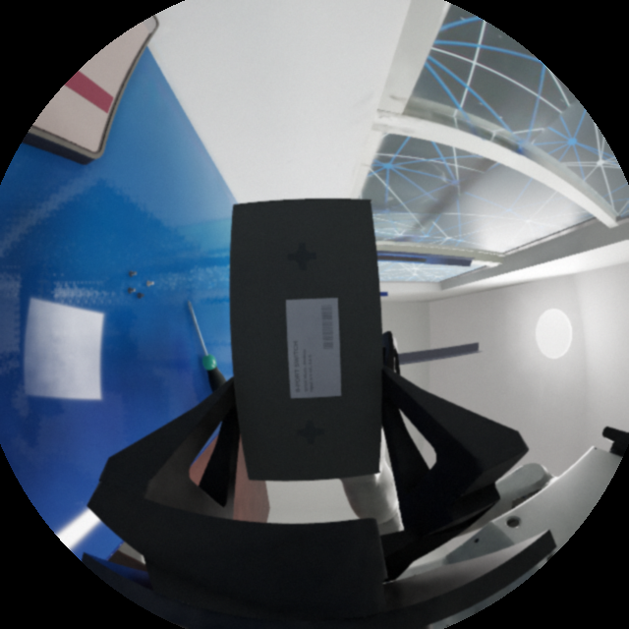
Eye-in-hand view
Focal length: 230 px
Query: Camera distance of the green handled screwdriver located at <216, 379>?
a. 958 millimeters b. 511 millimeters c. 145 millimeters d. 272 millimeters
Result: d.
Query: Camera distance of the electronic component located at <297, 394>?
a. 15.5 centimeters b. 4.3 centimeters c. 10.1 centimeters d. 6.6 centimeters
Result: c.
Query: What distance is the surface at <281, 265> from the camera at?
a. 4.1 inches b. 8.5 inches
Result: a.
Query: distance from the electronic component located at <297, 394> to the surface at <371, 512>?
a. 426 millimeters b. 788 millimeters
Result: a.
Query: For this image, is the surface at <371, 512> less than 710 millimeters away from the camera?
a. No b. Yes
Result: b.
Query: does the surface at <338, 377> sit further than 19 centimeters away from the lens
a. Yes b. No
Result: b.
